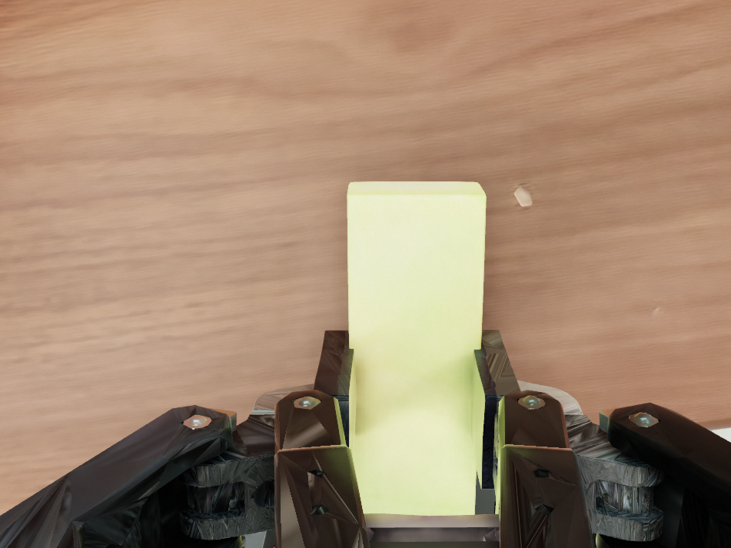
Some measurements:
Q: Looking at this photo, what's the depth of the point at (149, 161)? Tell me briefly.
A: 0.202 meters.
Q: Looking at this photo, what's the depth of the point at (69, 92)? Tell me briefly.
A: About 0.197 meters from the camera.
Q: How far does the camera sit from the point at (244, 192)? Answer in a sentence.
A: It's about 0.203 meters away.
